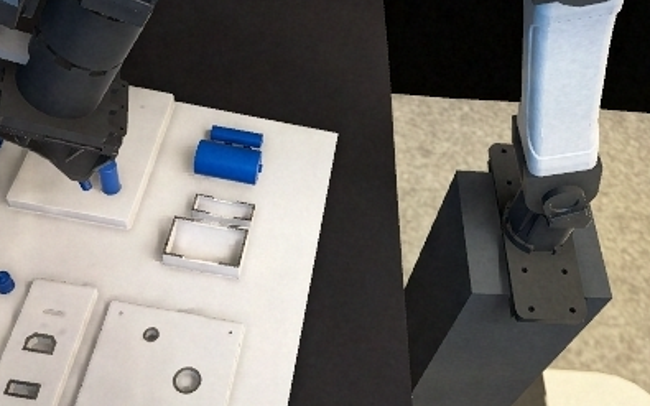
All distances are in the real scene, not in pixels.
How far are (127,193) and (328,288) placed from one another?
0.198 m

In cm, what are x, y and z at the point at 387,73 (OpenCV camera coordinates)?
(6.9, -14.4, 84.7)

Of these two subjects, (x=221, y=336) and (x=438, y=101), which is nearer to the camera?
(x=221, y=336)

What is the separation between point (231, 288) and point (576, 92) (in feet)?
1.092

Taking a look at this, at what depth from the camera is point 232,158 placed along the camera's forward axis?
0.713 metres

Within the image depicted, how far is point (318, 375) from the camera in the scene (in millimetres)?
653

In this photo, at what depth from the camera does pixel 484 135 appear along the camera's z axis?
194.0 cm

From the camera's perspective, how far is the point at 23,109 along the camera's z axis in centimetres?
52.3

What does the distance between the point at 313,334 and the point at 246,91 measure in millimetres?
278

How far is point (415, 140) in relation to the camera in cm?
190.5

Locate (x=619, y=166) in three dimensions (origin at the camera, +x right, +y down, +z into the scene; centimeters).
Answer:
(75.8, -9.2, 193.7)

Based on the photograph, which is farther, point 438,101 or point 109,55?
point 438,101

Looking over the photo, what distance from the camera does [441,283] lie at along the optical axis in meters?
0.825

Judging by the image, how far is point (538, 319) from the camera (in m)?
0.696

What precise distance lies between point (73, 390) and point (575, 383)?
0.924 metres

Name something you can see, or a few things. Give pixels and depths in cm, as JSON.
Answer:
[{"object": "large blue cylinder", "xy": [246, 160], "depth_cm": 71.4}, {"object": "thin blue rod", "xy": [218, 133], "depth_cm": 75.0}]

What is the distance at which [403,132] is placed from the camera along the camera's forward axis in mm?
1915

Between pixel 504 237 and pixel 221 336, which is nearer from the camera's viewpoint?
pixel 221 336
